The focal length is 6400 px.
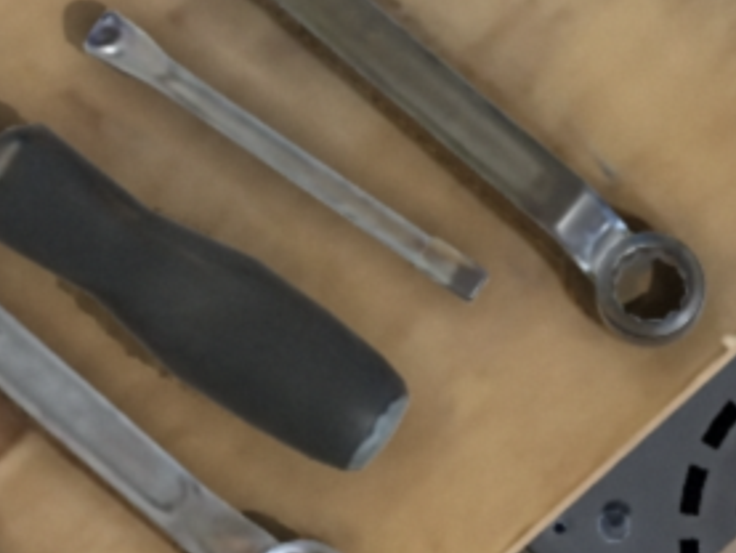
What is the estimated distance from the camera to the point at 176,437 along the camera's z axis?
155.4 centimetres

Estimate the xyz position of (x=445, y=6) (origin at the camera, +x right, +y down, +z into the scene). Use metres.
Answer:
(0.019, -0.066, 1.573)

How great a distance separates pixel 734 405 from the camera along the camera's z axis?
6.007 feet

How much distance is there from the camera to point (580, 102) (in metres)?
1.57

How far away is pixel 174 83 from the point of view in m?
1.56

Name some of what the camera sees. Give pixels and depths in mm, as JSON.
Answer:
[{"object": "offset ring spanner", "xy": [599, 256], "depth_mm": 1549}, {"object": "black handled screwdriver", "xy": [110, 232], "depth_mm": 1534}]

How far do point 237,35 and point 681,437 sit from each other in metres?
0.30

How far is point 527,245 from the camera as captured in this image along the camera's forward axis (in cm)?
156.1

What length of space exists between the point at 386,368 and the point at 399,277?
37mm

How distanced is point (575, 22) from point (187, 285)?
0.12 meters

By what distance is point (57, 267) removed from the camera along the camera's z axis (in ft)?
5.05

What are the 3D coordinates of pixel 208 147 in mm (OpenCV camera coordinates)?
(-39, -32, 1567)

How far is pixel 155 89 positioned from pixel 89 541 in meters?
0.11

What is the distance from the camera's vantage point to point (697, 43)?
157.0cm

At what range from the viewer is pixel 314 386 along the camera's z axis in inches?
59.91
